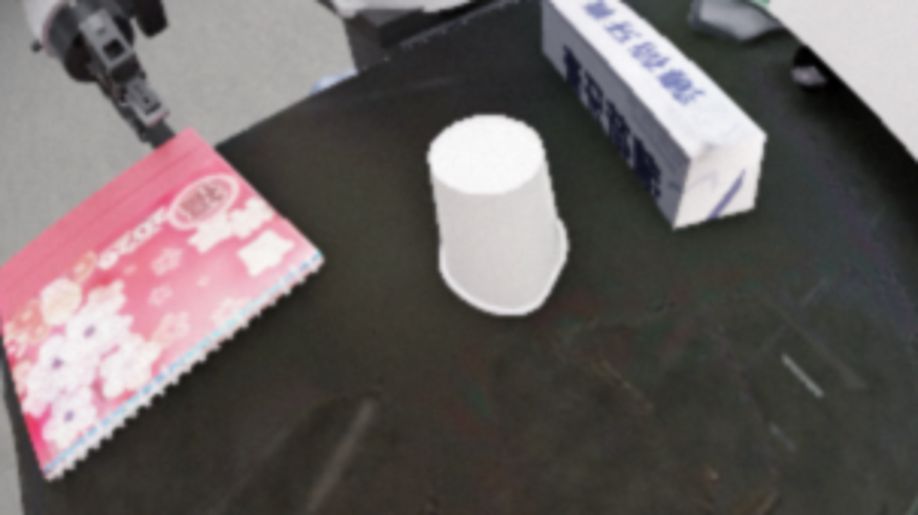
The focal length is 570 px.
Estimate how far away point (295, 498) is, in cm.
24.4
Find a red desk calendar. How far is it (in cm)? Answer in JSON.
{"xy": [110, 271], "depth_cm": 33.9}
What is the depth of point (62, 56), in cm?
40.5
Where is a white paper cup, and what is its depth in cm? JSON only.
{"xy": [510, 262], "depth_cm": 27.6}
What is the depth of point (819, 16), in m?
0.324
